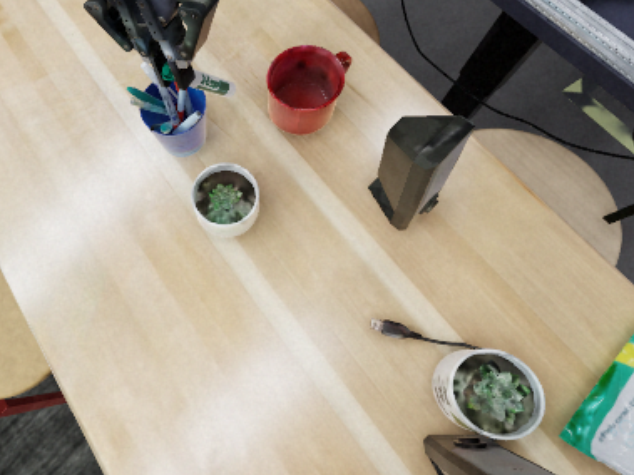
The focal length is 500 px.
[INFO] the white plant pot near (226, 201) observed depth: 59 centimeters
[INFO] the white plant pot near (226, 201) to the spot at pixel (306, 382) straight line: 22 centimeters
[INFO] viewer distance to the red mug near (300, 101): 68 centimeters
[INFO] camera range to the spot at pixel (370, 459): 60 centimeters
